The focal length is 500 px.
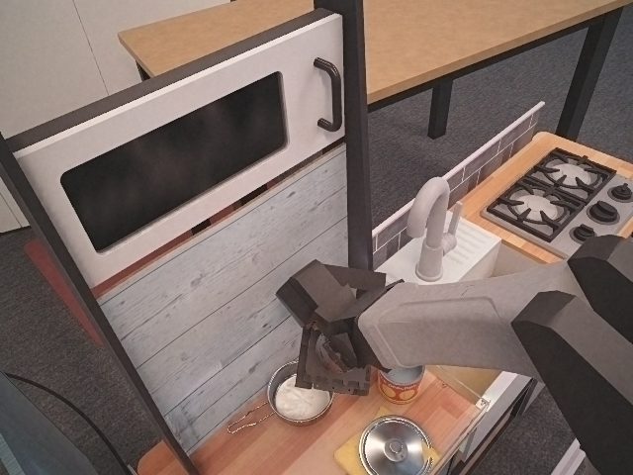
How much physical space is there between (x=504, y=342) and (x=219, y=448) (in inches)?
19.66

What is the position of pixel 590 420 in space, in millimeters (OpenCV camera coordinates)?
(144, 96, 263)

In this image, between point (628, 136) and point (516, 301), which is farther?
point (628, 136)

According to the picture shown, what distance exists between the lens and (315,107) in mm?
523

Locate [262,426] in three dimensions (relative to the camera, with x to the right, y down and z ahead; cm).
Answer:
(-7.5, 26.3, 70.2)

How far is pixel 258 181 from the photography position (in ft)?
1.694

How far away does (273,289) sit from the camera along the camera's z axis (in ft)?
2.059

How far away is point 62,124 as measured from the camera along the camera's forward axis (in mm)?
367

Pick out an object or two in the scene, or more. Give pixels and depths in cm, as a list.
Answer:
- microwave door (191, 128): 43.0 cm
- tap spout (421, 207): 70.0 cm
- silver container (314, 401): 72.3 cm
- tap lever (452, 237): 86.7 cm
- yellow cloth (350, 451): 66.5 cm

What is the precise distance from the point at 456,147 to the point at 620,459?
6.233 ft

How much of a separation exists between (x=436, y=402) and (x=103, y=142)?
1.841 feet

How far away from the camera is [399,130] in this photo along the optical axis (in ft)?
7.124

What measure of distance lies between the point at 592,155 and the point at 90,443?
1.362 m

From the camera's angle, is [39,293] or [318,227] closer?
[318,227]

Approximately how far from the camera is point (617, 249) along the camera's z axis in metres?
0.287

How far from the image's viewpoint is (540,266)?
32.0 centimetres

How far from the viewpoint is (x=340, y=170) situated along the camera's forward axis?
2.002 feet

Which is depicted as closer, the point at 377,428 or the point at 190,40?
the point at 377,428
